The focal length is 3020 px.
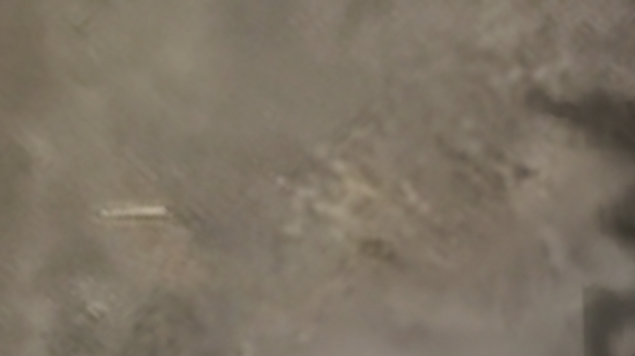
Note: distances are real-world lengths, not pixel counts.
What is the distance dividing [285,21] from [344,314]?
0.649ft

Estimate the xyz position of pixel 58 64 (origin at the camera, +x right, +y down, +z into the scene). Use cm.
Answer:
(-16.0, -7.0, 187.2)

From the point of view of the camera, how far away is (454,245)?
1.894m

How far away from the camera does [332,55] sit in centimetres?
192.2

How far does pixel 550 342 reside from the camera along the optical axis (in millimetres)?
1886

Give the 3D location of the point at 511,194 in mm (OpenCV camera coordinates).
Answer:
(123, 10, 1918)

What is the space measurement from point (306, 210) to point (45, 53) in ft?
0.616

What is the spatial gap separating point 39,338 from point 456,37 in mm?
348

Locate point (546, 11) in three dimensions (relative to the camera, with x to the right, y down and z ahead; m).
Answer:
(0.150, -0.109, 1.973)

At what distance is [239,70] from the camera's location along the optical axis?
1902 mm

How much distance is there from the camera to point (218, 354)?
5.997ft

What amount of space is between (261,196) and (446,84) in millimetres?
150

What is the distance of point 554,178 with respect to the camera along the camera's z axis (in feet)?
6.330

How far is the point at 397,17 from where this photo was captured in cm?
194.4

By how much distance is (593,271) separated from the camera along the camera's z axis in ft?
6.272

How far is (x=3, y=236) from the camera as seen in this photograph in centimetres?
182.1

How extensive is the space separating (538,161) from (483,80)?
0.064m
